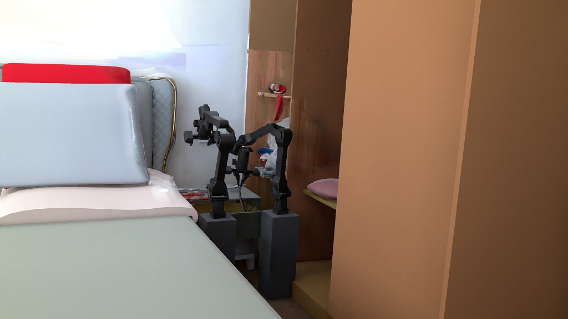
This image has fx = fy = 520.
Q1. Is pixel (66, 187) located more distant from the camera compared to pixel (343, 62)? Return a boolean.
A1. false

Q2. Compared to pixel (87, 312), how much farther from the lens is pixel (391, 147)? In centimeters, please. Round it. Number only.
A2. 57

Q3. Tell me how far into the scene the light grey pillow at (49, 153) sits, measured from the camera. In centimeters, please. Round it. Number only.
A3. 223

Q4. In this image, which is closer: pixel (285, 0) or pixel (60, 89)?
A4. pixel (60, 89)

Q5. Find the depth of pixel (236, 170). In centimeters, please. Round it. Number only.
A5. 269

